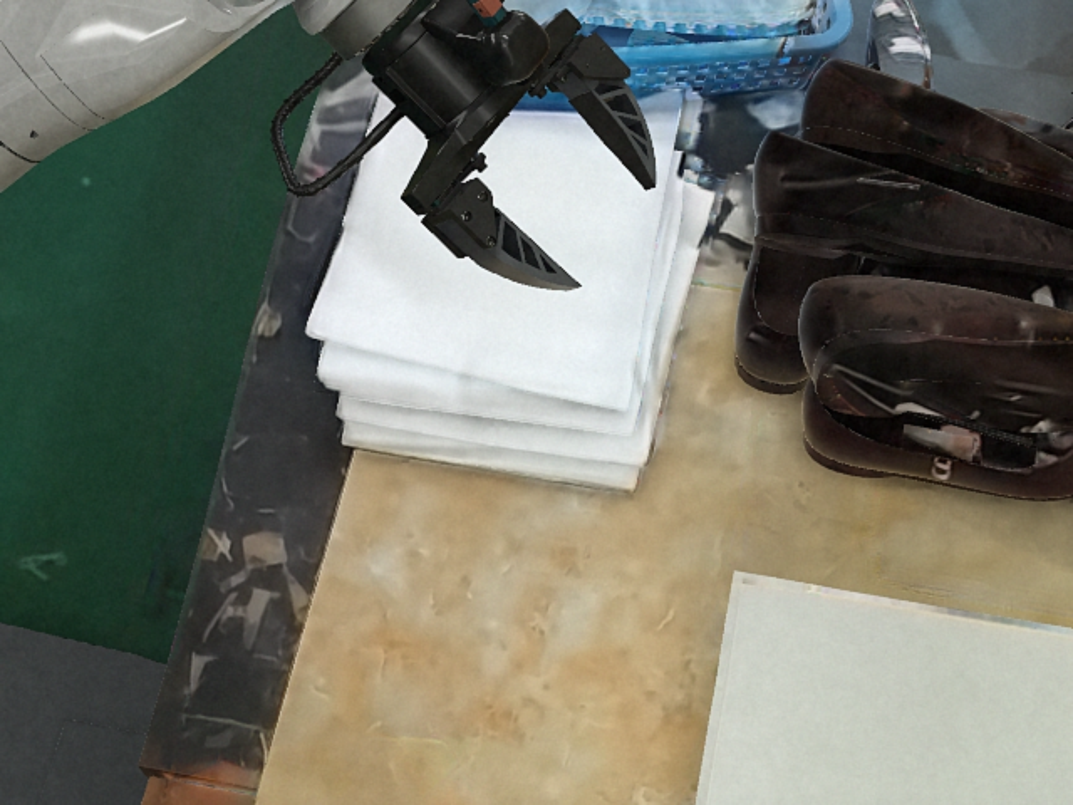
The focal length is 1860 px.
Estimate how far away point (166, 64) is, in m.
0.975
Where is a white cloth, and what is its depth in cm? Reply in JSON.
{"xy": [341, 368], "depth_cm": 128.3}
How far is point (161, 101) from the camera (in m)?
2.303
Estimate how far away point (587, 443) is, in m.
1.258
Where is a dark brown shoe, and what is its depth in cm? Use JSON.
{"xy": [800, 210], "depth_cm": 120.7}
